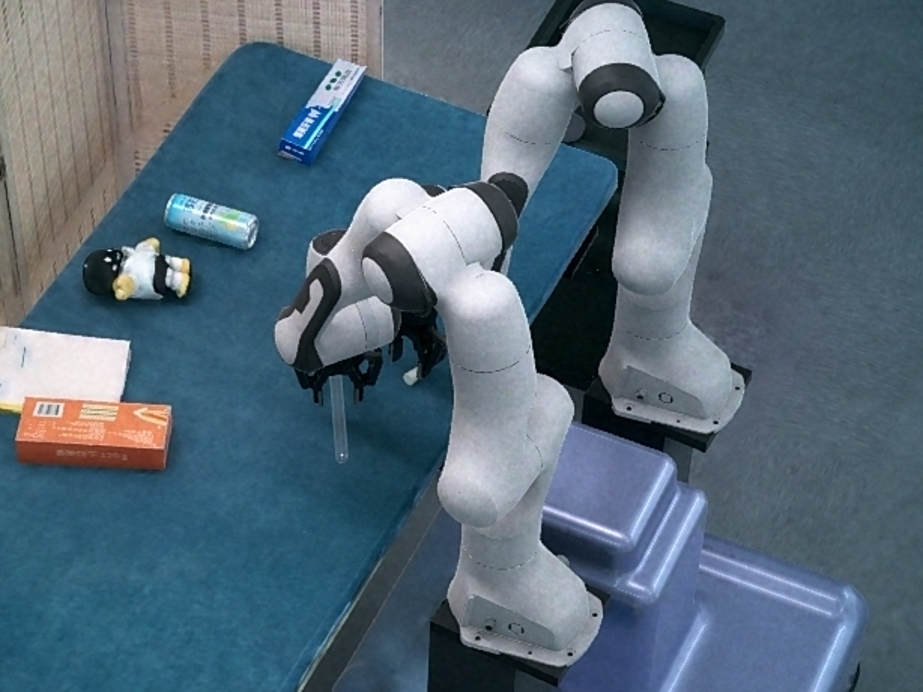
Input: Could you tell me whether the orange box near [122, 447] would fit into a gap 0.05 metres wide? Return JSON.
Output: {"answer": false}
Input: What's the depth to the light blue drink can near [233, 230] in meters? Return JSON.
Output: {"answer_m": 4.54}
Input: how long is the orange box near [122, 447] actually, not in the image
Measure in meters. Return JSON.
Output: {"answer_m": 0.23}
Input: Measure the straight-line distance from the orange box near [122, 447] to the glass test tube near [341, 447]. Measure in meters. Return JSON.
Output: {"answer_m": 0.33}
